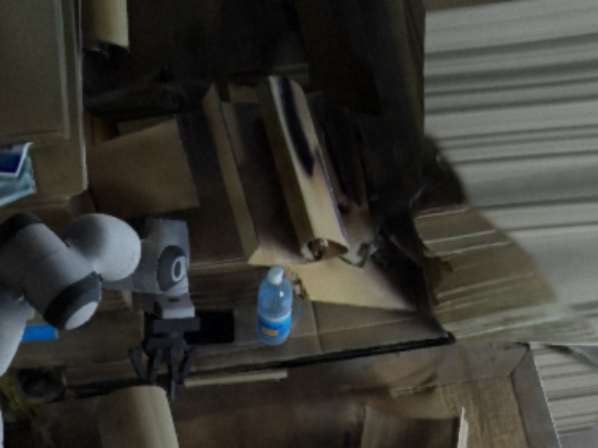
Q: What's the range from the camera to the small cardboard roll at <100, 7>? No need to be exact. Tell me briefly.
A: It's 15 ft away.
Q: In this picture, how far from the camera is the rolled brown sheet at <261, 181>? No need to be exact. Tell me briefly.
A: The rolled brown sheet at <261, 181> sits about 14 ft away.
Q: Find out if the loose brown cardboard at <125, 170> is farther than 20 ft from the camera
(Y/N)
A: N.
